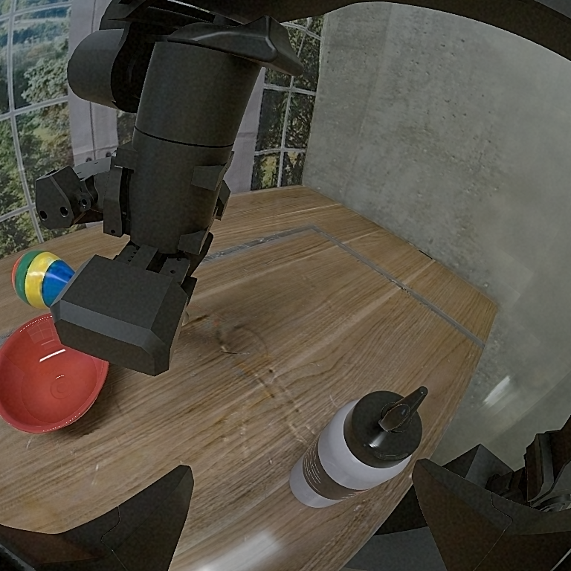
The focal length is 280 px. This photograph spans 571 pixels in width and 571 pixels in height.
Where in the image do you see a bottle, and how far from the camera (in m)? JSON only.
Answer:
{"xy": [328, 465], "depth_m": 0.153}

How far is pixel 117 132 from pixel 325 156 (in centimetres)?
64.2

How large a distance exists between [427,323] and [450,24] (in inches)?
29.65

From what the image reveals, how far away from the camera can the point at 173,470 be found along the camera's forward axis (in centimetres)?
8.0

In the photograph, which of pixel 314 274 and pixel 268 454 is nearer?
pixel 268 454

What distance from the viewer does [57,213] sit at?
0.368 ft

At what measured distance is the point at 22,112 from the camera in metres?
0.279

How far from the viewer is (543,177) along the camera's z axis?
40.2cm

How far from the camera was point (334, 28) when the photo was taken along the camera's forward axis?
634 mm

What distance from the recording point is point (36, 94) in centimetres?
27.8

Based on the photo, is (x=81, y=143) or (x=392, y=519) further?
(x=81, y=143)

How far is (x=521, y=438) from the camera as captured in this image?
0.551 meters

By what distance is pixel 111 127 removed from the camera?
43.7 centimetres

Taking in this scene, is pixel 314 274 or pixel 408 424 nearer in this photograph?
pixel 408 424

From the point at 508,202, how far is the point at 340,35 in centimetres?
70.9

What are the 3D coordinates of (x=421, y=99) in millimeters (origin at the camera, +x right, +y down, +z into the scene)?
(354, -484, 560)

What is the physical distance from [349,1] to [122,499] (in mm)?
399

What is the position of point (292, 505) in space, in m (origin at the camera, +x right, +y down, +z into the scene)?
(0.007, 0.217, 0.218)
